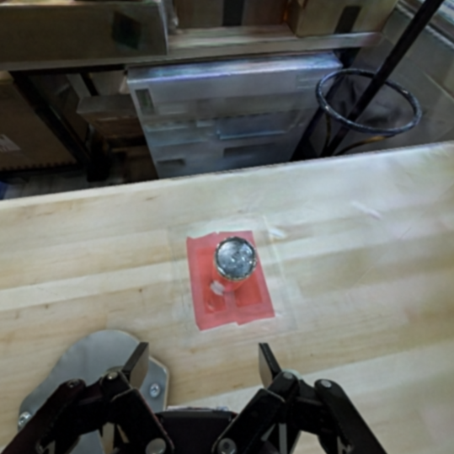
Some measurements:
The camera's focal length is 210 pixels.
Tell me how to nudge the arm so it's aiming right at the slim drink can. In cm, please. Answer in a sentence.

The in-plane displacement between the gripper axis and the slim drink can amounts to 2.4 centimetres to the right and 4.8 centimetres up.

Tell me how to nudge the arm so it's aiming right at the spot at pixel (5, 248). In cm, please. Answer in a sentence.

The in-plane displacement between the gripper axis and the spot at pixel (5, 248) amounts to 37.9 centimetres to the left and 6.6 centimetres up.

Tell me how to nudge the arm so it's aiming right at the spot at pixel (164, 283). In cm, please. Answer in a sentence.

The in-plane displacement between the gripper axis and the spot at pixel (164, 283) amounts to 7.7 centimetres to the left and 0.7 centimetres up.

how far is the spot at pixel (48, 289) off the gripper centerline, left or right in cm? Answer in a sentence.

To be in line with the spot at pixel (48, 289), the fingertips should slide 27.5 centimetres to the left.

